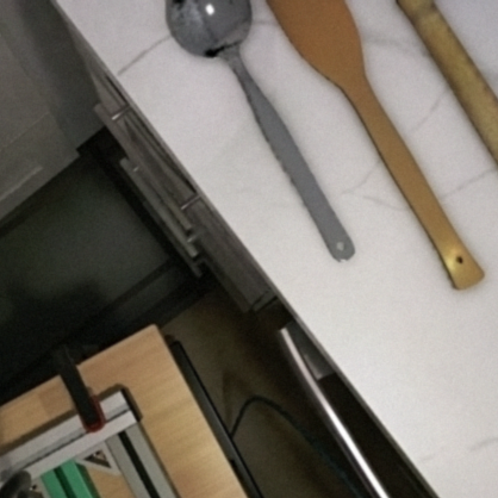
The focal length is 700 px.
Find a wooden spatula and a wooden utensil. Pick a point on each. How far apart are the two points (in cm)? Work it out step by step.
Wooden spatula: pixel (324, 48), depth: about 58.0 cm
Wooden utensil: pixel (458, 63), depth: about 57.2 cm
Difference across the image: about 10.8 cm
Depth difference = 58.0 - 57.2 = 0.8 cm
Distance = sqrt(difference across the image^2 + depth difference^2) = sqrt(10.8^2 + 0.8^2) = 10.8 cm
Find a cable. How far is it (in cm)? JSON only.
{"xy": [346, 479], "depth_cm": 96.1}
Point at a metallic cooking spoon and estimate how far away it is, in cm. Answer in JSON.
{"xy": [218, 31], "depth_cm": 58.8}
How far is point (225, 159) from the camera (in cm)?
58.1
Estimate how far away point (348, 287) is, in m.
0.568
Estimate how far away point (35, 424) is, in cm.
76.2
